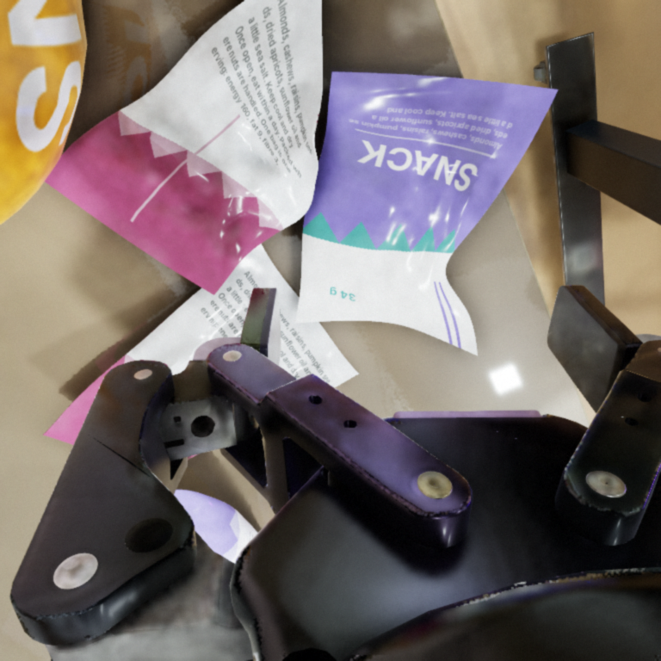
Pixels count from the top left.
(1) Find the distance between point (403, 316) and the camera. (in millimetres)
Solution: 213 millimetres
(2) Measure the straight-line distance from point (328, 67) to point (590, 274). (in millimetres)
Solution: 1091 millimetres
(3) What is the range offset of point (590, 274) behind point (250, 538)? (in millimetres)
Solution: 852 millimetres
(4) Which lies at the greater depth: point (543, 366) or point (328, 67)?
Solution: point (543, 366)
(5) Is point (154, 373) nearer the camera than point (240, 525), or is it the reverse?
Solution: point (154, 373)
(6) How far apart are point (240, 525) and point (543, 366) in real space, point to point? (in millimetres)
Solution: 161 millimetres
